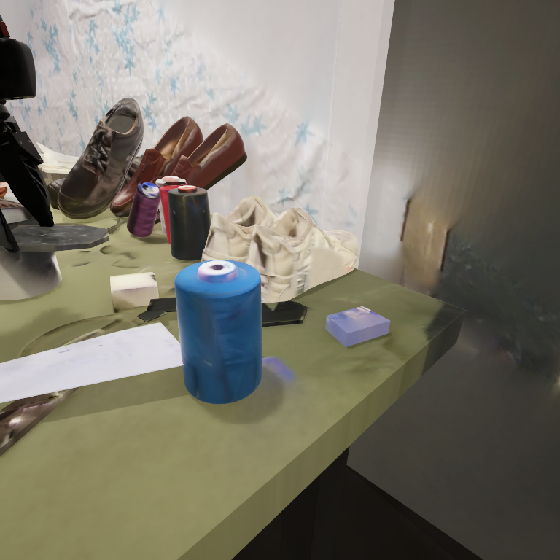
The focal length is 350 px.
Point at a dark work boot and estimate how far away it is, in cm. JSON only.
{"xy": [110, 165], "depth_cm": 73.4}
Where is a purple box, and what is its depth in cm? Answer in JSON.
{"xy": [347, 329], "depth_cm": 36.9}
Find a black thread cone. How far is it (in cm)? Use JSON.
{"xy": [187, 208], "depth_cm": 53.0}
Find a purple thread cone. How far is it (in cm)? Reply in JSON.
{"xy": [144, 205], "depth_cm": 60.0}
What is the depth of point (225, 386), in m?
0.28
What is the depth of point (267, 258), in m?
0.44
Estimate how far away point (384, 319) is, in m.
0.39
